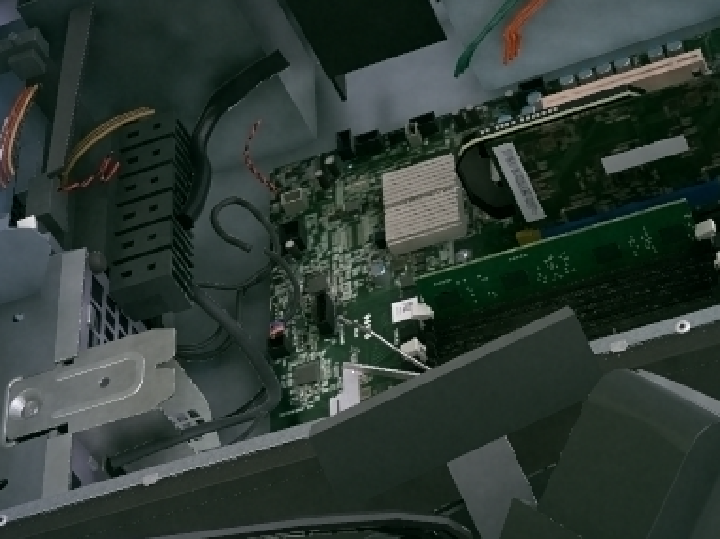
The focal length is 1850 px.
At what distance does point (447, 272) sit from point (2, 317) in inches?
8.57

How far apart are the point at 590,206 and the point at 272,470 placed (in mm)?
274

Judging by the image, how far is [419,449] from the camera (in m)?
0.566

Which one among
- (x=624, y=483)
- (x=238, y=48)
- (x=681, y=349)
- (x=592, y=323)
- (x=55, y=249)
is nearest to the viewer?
(x=624, y=483)

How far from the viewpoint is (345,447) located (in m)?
0.567

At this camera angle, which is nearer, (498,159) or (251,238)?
(498,159)

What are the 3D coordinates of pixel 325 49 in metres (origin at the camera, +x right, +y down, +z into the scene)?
(-0.018, -0.116, 0.975)

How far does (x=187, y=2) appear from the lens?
96.0 centimetres

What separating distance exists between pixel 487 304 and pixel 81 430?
0.203 m

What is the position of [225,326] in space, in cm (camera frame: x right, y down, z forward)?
(-6.8, 2.9, 93.9)

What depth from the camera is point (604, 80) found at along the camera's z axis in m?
0.948

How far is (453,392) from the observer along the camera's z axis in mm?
565

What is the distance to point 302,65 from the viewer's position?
105.6 centimetres

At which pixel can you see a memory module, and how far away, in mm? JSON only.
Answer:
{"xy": [602, 253], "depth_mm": 868}

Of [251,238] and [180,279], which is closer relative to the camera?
[180,279]

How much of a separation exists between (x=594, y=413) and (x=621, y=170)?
39.8 cm

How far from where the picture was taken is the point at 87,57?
0.984m

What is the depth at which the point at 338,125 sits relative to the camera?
1039mm
